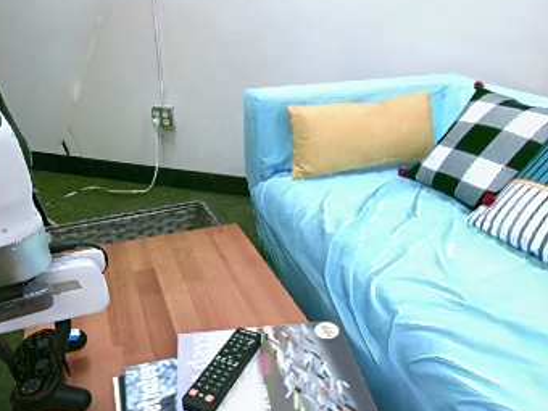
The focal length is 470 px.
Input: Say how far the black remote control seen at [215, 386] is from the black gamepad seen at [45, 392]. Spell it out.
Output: two hundred seven millimetres
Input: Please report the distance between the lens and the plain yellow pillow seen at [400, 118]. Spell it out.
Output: one thousand five hundred twenty-nine millimetres
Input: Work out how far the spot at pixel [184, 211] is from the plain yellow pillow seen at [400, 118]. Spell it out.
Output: seven hundred fifty-six millimetres
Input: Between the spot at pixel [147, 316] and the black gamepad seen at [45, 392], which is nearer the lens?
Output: the black gamepad seen at [45, 392]
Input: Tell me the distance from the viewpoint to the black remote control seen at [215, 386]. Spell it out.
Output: six hundred twenty-one millimetres
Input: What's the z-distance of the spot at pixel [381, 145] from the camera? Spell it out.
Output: one thousand five hundred six millimetres
